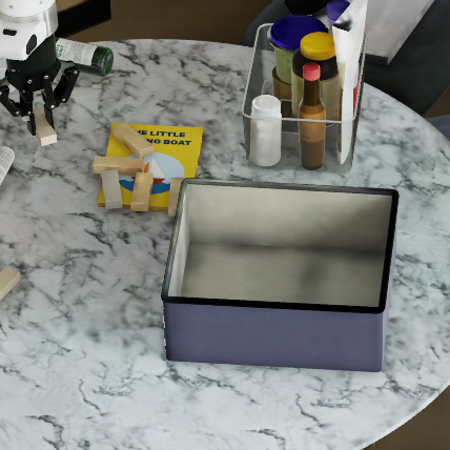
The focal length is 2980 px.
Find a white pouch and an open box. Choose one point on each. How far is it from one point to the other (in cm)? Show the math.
White pouch: at (350, 31), depth: about 432.1 cm
Open box: at (311, 274), depth: about 423.5 cm
Difference in the image plane: about 35.3 cm
Depth difference = 432.1 - 423.5 = 8.6 cm
Straight-line distance = sqrt(difference in the image plane^2 + depth difference^2) = sqrt(35.3^2 + 8.6^2) = 36.3 cm
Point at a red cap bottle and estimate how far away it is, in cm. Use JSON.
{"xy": [310, 91], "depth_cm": 435.5}
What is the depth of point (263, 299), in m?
4.20
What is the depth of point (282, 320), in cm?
402.9
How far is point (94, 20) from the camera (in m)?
5.02
